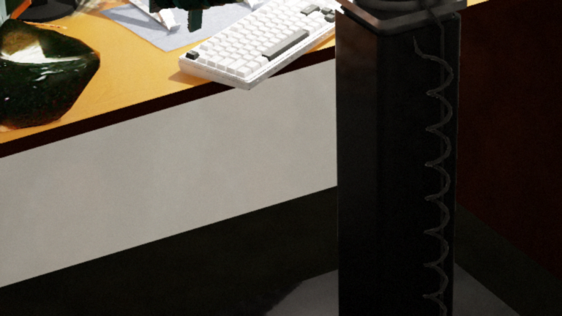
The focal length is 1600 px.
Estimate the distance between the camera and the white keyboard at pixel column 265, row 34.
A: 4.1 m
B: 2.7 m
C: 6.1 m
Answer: B: 2.7 m
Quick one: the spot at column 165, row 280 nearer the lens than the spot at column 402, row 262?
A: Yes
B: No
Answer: B: No
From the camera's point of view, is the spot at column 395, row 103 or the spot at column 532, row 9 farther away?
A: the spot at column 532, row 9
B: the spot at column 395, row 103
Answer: A: the spot at column 532, row 9
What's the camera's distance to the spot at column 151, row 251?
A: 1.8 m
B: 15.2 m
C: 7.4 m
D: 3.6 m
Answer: D: 3.6 m
